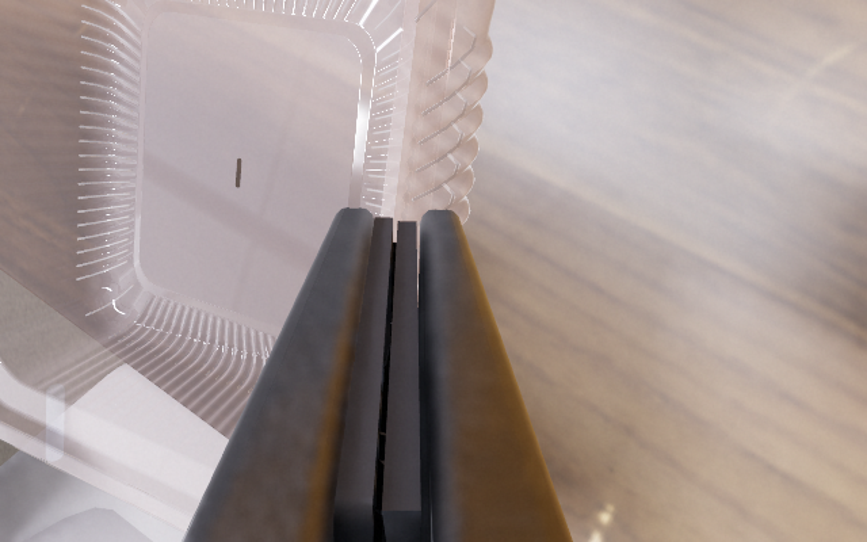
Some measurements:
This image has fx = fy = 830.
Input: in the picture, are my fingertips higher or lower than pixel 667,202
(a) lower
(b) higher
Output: a
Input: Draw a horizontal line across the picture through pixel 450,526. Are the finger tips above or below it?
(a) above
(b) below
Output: a
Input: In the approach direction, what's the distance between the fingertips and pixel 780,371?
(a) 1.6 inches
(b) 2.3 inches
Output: b
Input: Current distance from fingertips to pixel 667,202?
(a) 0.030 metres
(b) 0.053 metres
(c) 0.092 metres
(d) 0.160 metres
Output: c
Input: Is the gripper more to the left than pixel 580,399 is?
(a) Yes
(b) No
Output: a
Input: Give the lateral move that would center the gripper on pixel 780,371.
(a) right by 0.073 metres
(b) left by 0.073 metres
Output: a
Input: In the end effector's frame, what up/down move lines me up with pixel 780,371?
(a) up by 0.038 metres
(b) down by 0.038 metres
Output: b
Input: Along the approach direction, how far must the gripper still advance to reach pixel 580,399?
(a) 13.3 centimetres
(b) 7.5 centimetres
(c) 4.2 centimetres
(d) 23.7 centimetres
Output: b
